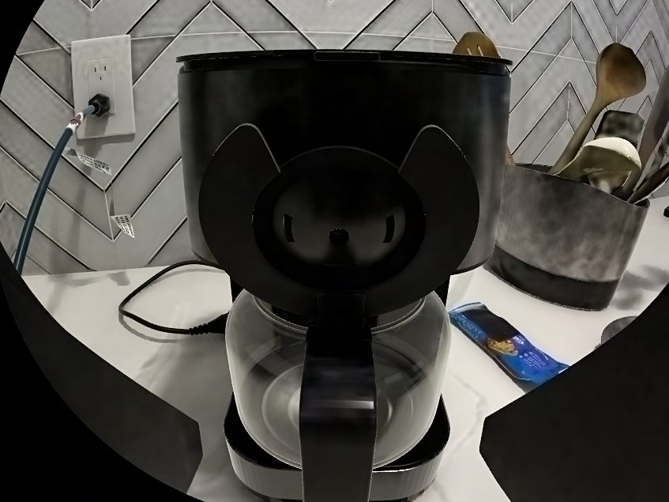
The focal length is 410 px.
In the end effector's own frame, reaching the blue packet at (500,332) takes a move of 16.7 cm right, 7.3 cm down and 26.6 cm forward.
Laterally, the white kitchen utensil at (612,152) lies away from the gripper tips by 31.9 cm right.
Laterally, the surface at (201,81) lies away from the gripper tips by 4.8 cm left.
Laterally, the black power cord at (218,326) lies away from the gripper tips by 10.5 cm left.
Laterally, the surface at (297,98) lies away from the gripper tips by 1.4 cm left.
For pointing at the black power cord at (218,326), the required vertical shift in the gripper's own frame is down.
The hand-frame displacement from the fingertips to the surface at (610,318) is 32.3 cm right, 8.2 cm down and 28.3 cm forward.
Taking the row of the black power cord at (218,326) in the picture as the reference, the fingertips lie below it.
